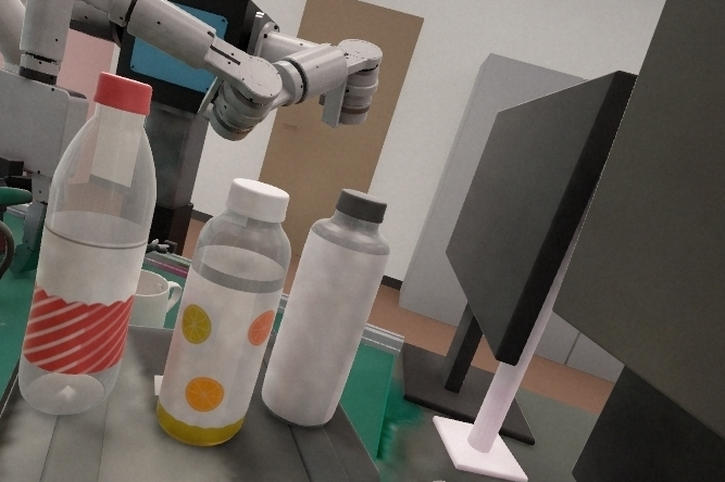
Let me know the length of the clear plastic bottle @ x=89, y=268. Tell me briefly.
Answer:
My estimate is 199 millimeters.
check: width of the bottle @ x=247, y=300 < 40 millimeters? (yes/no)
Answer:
no
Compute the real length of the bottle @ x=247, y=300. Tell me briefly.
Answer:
Maybe 160 millimeters.
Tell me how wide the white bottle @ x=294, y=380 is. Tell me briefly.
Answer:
64 millimeters or so.
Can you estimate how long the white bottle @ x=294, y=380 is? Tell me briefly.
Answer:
I make the white bottle @ x=294, y=380 about 171 millimeters.
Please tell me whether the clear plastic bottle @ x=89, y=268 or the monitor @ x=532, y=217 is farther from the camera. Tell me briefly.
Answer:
The monitor, I'd say.
